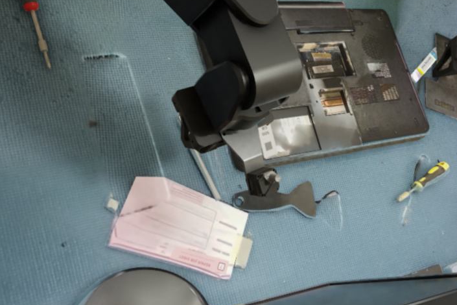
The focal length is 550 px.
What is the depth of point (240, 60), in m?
0.505
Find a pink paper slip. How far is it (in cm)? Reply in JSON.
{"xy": [177, 230], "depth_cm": 70.5}
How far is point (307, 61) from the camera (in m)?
0.887
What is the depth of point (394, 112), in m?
0.930
